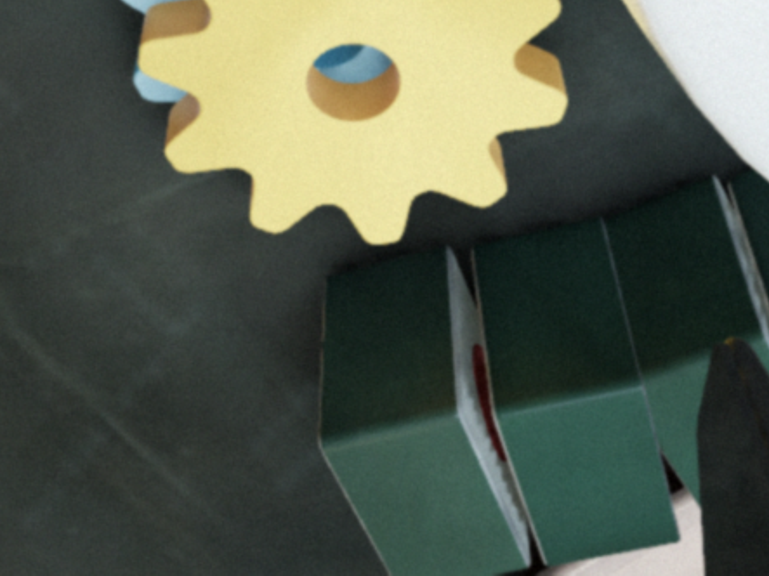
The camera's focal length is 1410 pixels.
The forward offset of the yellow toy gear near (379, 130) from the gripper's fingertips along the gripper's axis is 2.3 inches.
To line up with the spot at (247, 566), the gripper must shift left.
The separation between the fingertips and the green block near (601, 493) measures 3.5 inches.
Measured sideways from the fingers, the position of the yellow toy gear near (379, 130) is 0.4 inches to the right.
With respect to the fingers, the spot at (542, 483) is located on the right.
